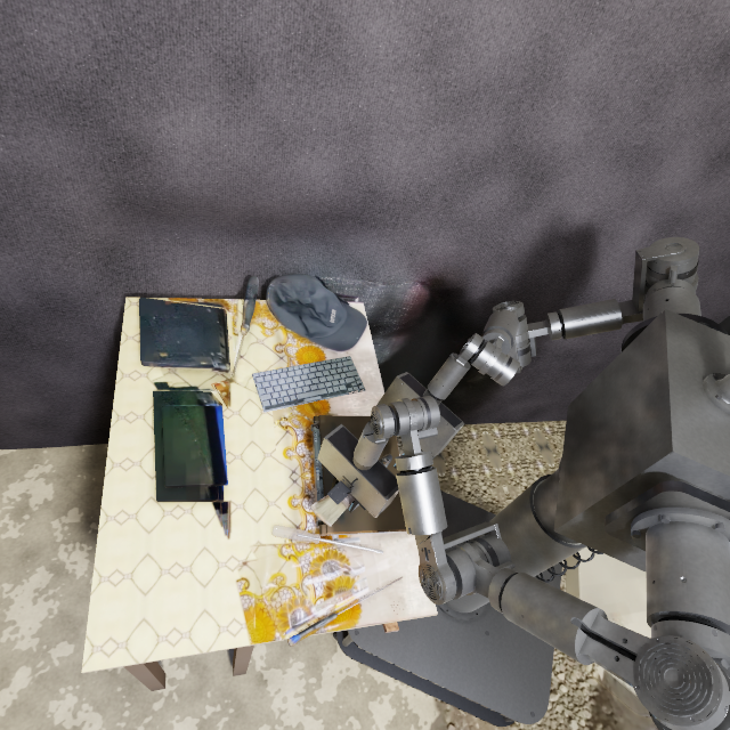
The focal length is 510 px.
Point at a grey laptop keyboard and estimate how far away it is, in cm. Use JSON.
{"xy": [285, 390], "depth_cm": 120.5}
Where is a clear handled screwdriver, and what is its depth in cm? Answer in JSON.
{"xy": [301, 537], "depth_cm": 99.5}
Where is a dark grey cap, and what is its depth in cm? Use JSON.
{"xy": [316, 306], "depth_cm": 136.2}
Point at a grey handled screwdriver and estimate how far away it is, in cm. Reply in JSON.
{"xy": [248, 310], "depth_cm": 130.5}
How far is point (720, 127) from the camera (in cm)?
129.2
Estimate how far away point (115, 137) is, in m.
1.023
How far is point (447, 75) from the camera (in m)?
1.065
